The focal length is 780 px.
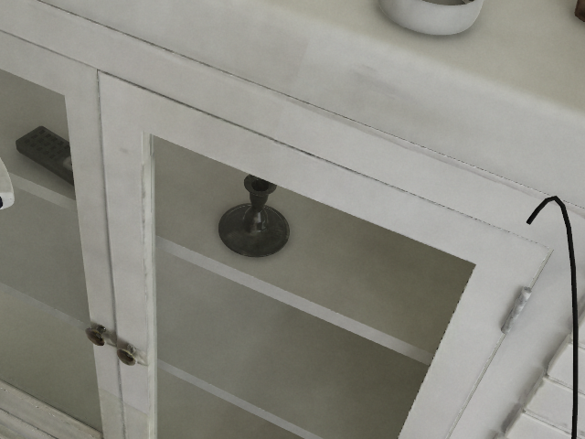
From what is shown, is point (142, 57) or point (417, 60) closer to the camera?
point (417, 60)

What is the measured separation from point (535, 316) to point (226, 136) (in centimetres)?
35.8

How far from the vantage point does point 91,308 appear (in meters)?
1.148

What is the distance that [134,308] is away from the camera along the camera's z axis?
1085 millimetres

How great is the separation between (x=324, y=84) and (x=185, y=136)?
19.1 cm

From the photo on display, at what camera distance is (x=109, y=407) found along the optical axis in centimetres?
134.6

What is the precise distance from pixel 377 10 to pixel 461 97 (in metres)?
0.113

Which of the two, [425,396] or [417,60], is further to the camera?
[425,396]

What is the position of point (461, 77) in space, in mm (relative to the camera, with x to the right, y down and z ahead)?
(137, -116, 634)

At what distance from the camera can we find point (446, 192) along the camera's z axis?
2.361 ft

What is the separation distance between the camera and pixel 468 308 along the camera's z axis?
2.653 ft

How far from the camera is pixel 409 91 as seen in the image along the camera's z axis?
0.661 meters

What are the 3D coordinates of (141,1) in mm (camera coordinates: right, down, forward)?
(-141, -204, 726)

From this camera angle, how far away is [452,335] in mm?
846

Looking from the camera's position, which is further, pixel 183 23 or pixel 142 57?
pixel 142 57

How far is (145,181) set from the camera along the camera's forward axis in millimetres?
902

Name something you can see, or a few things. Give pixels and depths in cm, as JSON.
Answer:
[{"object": "cabinet", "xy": [316, 315], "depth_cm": 94.7}]

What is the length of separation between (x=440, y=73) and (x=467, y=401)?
44.3 cm
